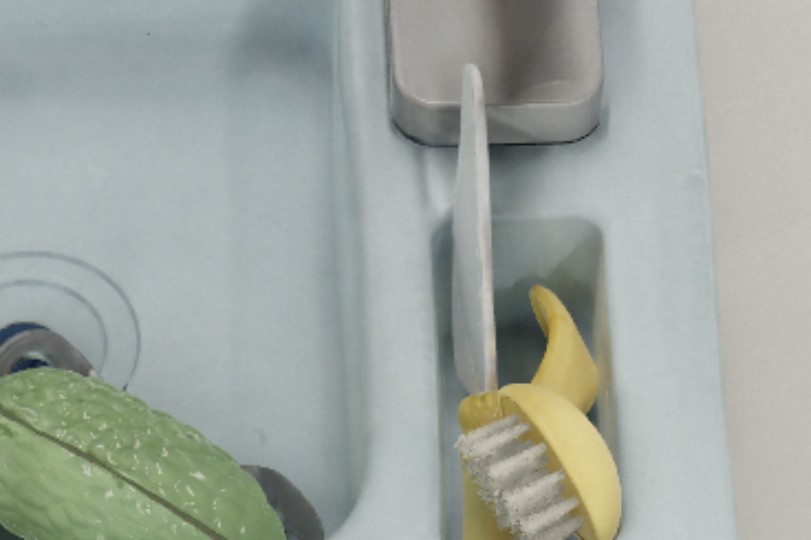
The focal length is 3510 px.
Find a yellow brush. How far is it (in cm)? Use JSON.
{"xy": [532, 470], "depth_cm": 77.8}
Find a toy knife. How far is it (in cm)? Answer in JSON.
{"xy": [468, 225], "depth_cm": 81.4}
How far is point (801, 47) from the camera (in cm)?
98.1
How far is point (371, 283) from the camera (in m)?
0.819
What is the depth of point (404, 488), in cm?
78.7
